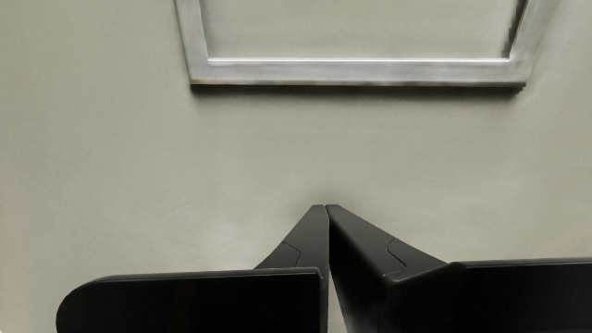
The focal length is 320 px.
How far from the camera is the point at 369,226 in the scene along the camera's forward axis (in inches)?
3.26

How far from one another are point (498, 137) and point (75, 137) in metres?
0.127

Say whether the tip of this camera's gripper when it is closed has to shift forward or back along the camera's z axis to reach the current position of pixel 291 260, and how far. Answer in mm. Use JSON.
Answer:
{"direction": "back", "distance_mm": 45}

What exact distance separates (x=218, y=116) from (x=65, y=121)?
4.9 centimetres

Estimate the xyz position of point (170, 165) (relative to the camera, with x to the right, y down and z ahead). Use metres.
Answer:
(-0.041, 0.000, 0.106)

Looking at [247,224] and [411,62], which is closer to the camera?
[411,62]

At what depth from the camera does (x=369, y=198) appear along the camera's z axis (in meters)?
0.106

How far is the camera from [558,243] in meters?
0.109

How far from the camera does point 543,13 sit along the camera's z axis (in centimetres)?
7.2

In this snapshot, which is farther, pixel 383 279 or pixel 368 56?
pixel 368 56

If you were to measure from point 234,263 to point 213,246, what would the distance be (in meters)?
0.011

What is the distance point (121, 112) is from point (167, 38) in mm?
28

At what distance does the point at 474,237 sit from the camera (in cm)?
11.1

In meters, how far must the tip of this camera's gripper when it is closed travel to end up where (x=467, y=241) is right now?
0.051

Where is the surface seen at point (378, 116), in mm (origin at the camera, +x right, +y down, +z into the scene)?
(23, -14, 91)

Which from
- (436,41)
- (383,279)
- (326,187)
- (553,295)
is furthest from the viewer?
(326,187)

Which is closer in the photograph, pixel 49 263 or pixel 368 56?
pixel 368 56

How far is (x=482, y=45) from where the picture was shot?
7.9 centimetres

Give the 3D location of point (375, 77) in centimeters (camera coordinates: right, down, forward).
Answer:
(2.0, -2.3, 8.3)

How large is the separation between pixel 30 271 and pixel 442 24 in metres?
0.182

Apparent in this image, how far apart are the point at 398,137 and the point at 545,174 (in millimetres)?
46

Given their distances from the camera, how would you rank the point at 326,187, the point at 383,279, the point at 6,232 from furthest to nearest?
the point at 6,232 > the point at 326,187 > the point at 383,279

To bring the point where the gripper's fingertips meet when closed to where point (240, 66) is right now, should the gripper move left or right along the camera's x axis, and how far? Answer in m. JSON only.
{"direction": "left", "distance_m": 0.024}

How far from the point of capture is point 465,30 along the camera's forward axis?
0.078 meters

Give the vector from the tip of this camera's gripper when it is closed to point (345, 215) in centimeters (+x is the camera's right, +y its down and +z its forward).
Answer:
(0.5, -0.4, -1.6)

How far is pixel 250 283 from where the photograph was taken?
3.4cm

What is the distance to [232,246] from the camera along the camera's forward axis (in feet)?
0.403
